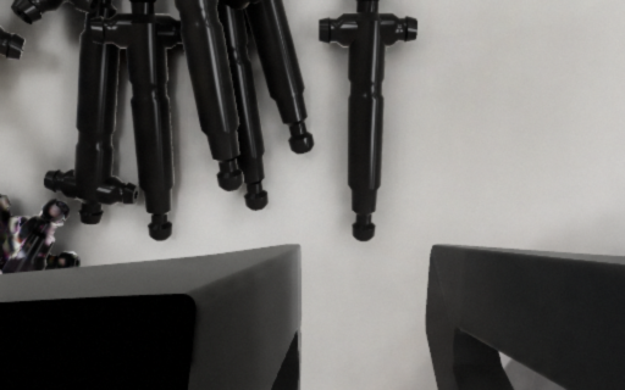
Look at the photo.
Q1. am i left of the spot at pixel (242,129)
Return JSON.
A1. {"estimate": false}

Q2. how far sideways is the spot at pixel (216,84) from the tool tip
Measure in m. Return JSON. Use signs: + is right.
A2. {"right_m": -0.027}

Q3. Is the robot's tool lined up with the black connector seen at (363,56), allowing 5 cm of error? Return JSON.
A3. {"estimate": true}

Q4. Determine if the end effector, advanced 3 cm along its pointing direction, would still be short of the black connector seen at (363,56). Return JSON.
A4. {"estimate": true}

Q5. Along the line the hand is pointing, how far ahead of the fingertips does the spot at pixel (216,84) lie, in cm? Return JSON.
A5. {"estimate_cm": 3.3}

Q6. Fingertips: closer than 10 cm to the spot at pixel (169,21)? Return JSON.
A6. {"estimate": true}

